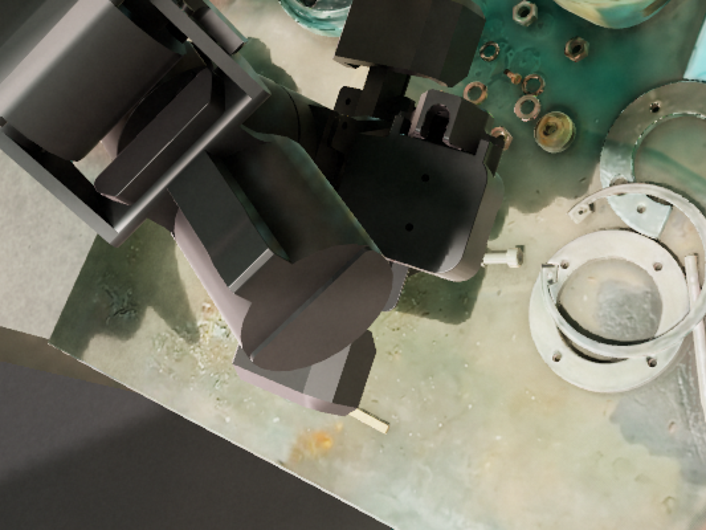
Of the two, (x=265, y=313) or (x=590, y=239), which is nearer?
(x=265, y=313)

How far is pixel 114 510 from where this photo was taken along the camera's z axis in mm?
1174

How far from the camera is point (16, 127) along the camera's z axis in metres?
0.424

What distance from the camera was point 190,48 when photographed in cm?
47.8

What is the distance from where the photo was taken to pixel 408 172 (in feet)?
1.676

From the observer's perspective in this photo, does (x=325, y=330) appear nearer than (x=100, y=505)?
Yes

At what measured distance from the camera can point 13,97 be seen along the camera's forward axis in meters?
0.420

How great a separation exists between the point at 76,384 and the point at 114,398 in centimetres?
5.5

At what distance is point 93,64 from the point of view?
0.419m

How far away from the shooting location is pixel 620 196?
0.659 metres

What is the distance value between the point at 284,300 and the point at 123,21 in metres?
0.102

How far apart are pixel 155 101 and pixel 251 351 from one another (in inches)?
3.94

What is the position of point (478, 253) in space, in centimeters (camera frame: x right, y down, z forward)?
(5.0, -0.4, 52.0)

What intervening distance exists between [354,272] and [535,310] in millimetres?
249

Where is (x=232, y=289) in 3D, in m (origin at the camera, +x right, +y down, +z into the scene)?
(-0.038, 0.008, 0.414)

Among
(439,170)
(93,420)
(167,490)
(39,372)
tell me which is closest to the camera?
(439,170)

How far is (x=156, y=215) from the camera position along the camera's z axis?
0.452 meters
